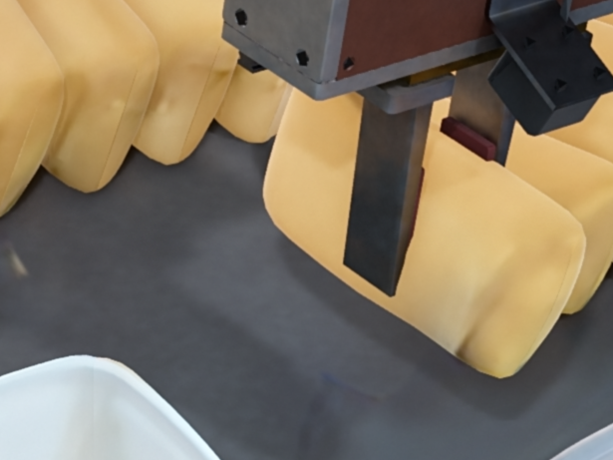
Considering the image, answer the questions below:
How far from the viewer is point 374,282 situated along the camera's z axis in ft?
3.804

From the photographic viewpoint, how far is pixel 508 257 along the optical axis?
1129mm

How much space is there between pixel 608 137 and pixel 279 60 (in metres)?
0.219

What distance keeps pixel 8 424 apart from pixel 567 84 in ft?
0.635

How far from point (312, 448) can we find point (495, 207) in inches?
4.74

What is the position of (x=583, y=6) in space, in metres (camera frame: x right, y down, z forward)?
(0.082, -0.066, 1.133)

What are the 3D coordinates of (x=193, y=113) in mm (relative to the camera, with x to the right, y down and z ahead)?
(-39, -41, 1332)

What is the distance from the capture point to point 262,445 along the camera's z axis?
47.88 inches

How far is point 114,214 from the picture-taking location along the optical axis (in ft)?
4.326

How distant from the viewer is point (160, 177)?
1.335 metres

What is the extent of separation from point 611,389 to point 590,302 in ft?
0.151

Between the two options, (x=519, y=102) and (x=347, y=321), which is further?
(x=347, y=321)

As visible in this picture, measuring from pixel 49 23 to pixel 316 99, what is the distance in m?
0.284

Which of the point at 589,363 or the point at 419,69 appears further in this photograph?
the point at 589,363

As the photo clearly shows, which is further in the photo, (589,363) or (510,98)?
(589,363)

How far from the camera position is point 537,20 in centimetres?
110.9

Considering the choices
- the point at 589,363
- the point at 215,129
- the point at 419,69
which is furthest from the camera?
the point at 215,129

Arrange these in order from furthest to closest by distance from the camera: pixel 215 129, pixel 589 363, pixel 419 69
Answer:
pixel 215 129
pixel 589 363
pixel 419 69

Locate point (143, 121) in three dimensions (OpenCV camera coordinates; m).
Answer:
(-0.057, -0.038, 1.334)

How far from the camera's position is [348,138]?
1.172 m

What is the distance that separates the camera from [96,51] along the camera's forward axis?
1.316 metres

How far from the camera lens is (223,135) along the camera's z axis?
1.354m

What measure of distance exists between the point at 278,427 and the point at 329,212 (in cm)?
8.7
